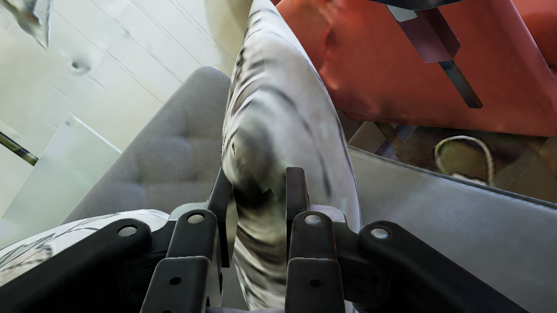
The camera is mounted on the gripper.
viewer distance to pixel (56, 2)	36.1 inches
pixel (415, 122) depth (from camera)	31.4 inches
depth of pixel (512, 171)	23.1 inches
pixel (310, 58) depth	34.7 inches
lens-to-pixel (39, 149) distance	37.7 inches
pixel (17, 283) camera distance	3.1 inches
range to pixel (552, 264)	13.0 inches
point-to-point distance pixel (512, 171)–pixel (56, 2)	43.2 inches
